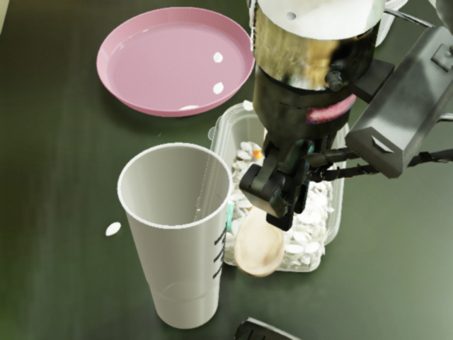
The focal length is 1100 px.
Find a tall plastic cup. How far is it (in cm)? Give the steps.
Position in the image: (180, 205)
Endpoints: (136, 249), (227, 219)
Span in the image = sqrt((227 - 136)^2 + (249 - 219)^2) = 96 px
Real span ≈ 8.5 cm
Distance from the camera = focal length * real span / span in the image = 1100 * 8.5 / 96 = 97.4 cm
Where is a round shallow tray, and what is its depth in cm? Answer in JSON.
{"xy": [173, 49], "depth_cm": 131.4}
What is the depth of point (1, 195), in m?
1.166
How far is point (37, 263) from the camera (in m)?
1.101
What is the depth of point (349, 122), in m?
1.225
